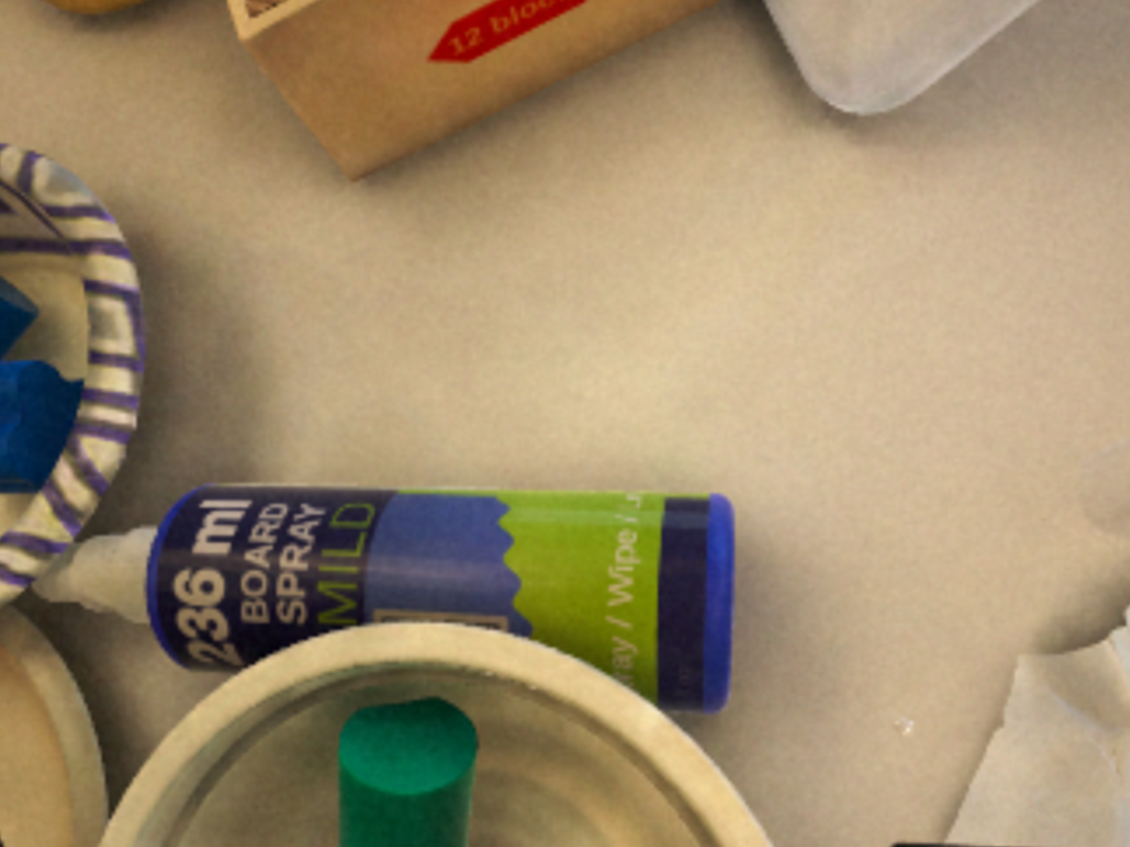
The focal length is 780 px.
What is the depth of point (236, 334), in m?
0.250
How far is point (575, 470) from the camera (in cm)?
21.8
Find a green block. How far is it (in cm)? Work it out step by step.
Location: (400, 782)
Edges: (340, 834), (467, 834)
Size in the image = 467 - 340 = 127 px
Real size ≈ 2.7 cm
Distance from the camera = focal length × real size / size in the image = 780 × 2.7 / 127 = 16.6 cm
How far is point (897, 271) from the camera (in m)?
0.206
